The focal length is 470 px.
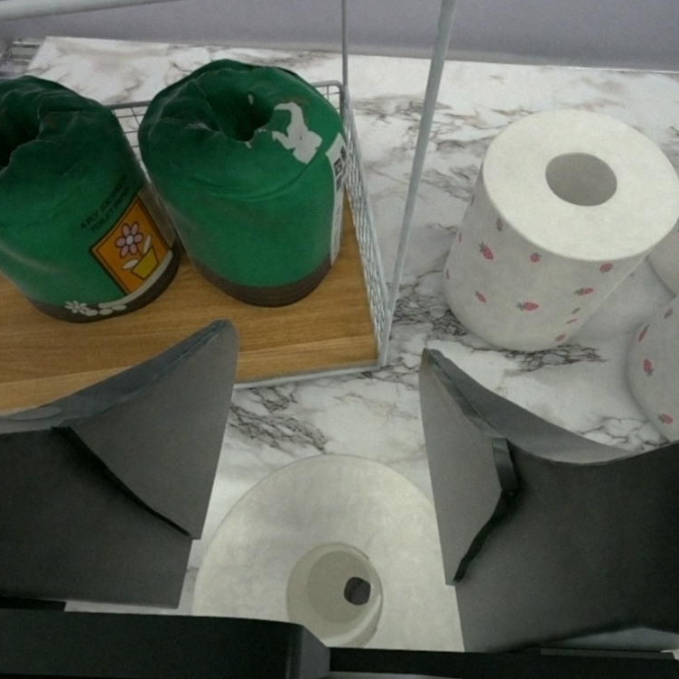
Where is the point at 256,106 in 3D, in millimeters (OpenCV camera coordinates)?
(-47, -133, 266)

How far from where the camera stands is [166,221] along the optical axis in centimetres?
33.6

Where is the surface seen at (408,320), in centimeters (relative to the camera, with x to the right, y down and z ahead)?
(5.2, -1.5, 35.0)

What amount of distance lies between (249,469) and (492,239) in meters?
0.206

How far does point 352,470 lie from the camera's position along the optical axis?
0.202 metres

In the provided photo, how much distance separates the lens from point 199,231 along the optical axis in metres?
0.280

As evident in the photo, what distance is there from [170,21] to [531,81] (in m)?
0.379

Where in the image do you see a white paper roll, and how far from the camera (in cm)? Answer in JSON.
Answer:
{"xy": [548, 190], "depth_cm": 25.4}

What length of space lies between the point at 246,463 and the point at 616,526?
0.281 m

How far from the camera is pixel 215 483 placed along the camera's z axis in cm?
30.0

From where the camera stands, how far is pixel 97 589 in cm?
7.9

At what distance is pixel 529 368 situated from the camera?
33.1 cm

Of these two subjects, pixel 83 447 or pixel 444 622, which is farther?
pixel 444 622

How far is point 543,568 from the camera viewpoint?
65 mm

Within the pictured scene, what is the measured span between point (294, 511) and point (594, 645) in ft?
0.475

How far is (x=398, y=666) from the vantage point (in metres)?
0.067

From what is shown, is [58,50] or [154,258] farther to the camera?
[58,50]

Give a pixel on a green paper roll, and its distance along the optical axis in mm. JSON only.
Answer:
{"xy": [221, 184], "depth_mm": 242}
